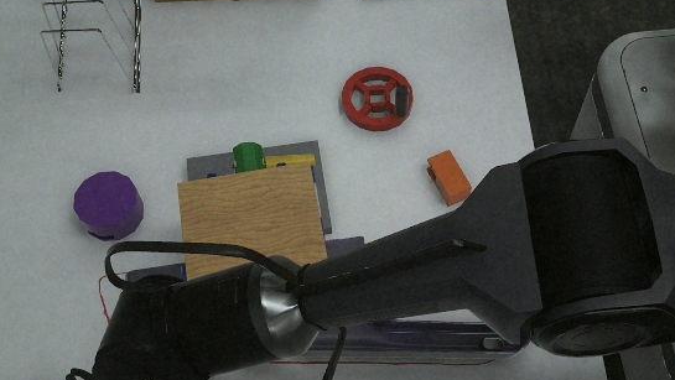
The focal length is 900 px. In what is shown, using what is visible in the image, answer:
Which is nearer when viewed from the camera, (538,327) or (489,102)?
(538,327)

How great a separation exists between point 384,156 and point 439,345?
0.202 metres

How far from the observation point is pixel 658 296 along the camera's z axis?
0.400m

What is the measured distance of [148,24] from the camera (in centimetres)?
98.1

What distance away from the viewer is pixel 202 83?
3.090 feet

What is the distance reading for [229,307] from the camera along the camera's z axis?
474 millimetres

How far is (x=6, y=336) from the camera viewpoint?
815mm

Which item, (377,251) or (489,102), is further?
(489,102)

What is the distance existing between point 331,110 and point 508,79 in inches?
7.41

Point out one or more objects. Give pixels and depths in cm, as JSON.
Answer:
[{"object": "handwheel", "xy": [396, 81], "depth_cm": 92.2}, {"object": "cap", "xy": [105, 208], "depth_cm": 83.8}, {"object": "clip", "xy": [439, 172], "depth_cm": 85.7}, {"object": "silver wire rack", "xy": [136, 64], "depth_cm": 94.1}]

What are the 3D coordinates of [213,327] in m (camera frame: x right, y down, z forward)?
(-0.066, 0.074, 0.482)

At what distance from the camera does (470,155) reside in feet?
2.924

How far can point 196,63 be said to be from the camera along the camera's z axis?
954 millimetres

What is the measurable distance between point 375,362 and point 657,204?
1.354 ft

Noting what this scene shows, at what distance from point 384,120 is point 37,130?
352 millimetres

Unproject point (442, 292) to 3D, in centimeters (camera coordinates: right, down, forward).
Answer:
(5.1, 5.0, 43.7)

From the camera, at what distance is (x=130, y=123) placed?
0.921m

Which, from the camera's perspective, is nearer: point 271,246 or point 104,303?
point 271,246
